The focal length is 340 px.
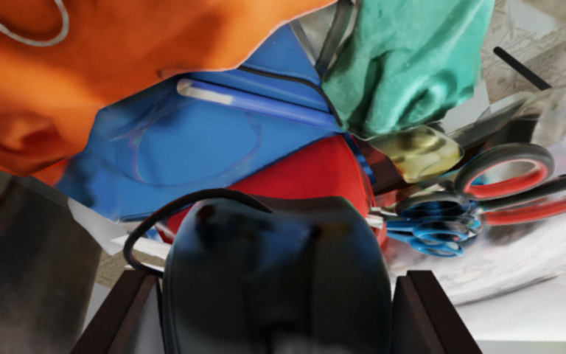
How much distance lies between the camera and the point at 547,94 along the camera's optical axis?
27.4 centimetres

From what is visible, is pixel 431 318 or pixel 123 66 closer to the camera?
pixel 431 318

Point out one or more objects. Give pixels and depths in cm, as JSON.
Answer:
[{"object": "blue scissors", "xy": [440, 244], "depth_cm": 23.6}, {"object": "black cable", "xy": [150, 223], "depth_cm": 8.8}, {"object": "slender blue cylinder", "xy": [210, 91], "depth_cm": 23.4}]

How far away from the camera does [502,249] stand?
0.261 meters

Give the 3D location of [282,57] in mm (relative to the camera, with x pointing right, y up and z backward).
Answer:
(0, 81, -234)

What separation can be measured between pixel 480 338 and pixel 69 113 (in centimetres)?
41.4

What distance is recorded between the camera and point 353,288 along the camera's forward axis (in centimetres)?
8.1

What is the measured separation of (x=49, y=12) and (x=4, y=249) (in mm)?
341

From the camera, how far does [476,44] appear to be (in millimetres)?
225

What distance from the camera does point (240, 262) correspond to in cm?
7.5

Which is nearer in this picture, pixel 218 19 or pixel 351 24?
pixel 218 19

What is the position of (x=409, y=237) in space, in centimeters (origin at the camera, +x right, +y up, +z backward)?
(9.2, -4.4, -25.0)

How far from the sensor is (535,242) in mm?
260

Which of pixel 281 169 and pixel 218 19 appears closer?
pixel 218 19

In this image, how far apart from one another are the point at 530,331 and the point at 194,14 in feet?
1.318

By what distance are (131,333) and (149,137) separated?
8.27 inches

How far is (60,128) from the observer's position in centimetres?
23.6

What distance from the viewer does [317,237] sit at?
83mm
